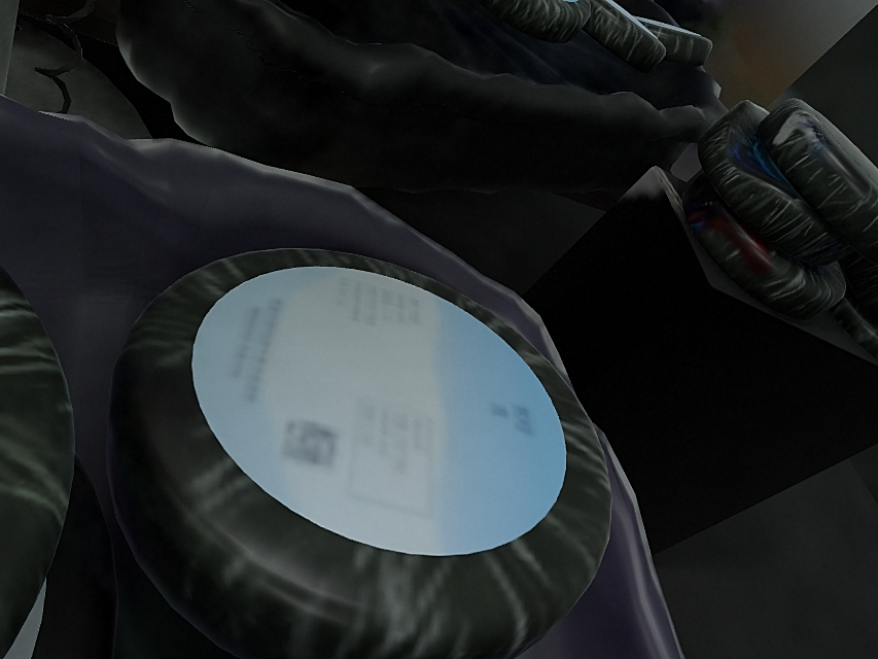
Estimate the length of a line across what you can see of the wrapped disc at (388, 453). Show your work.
True size ≈ 18.8 cm
Edges: (106, 453), (603, 453)
Size in pixels = 603 - 106 = 497 px
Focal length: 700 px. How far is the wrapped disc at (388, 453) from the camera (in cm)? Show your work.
Distance from the camera = focal length * true size / size in pixels = 700 * 18.8 / 497 = 26.5 cm
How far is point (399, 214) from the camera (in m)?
1.521
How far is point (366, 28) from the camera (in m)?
0.936
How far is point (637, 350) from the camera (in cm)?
77.0
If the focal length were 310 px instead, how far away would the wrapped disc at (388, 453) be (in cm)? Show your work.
Distance from the camera = focal length * true size / size in pixels = 310 * 18.8 / 497 = 11.7 cm
